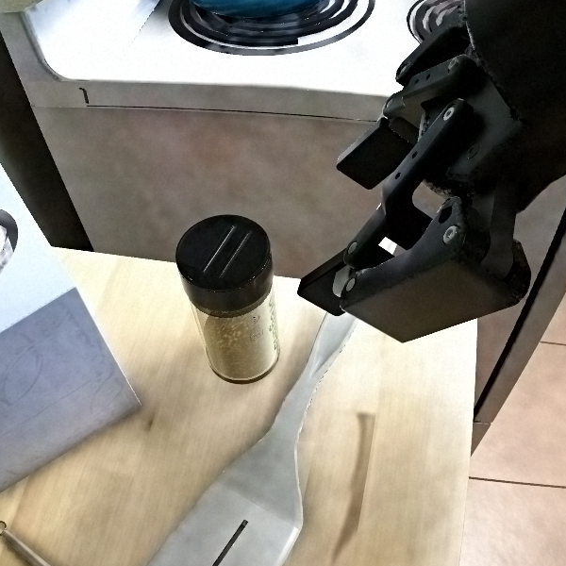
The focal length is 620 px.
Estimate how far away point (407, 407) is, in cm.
36.3
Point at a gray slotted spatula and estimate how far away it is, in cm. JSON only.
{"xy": [245, 493], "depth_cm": 33.8}
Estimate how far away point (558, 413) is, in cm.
126.3
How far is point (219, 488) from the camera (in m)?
0.34
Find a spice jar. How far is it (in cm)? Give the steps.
Location: (230, 342)
Opposite edges: (202, 344), (278, 329)
Apparent size = sqrt((278 - 202)**2 + (344 - 329)**2) = 77 px
Physical size ~ 4.5 cm
Distance = focal length * physical size / apparent size = 620 * 4.5 / 77 = 36.2 cm
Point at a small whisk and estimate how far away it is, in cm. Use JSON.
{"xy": [31, 557], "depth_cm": 31.9}
